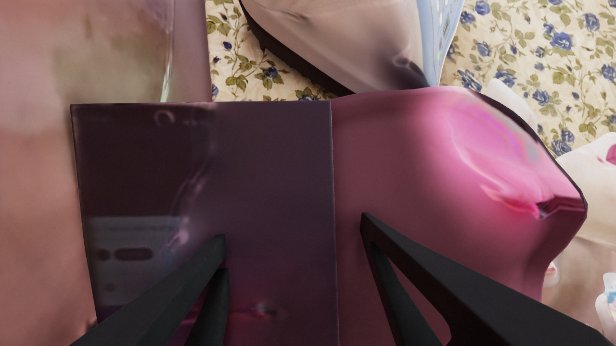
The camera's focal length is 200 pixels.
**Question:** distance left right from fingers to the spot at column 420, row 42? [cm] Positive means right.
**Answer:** 10.2

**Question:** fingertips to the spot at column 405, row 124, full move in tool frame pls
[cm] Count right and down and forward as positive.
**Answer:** (7.5, -4.1, 4.5)

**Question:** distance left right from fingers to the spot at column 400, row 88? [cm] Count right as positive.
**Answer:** 9.7

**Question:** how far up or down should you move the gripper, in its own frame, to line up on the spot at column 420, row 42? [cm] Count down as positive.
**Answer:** -9.0

